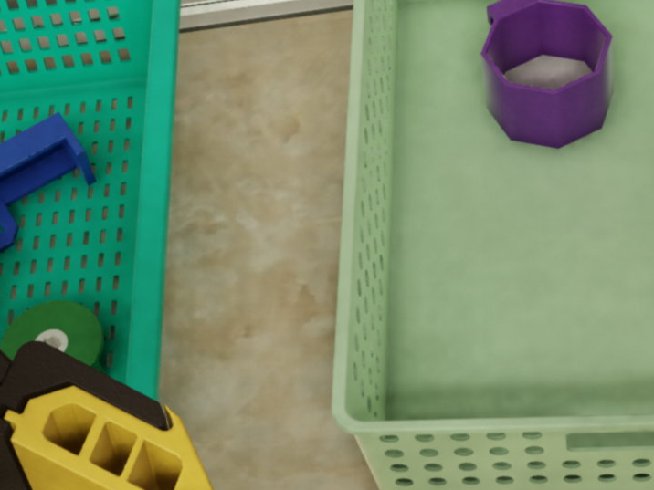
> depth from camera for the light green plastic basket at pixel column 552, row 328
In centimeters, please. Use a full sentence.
The distance between the camera and the light green plastic basket at pixel column 552, row 328 comes out to 81.0cm.
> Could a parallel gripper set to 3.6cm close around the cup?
No.
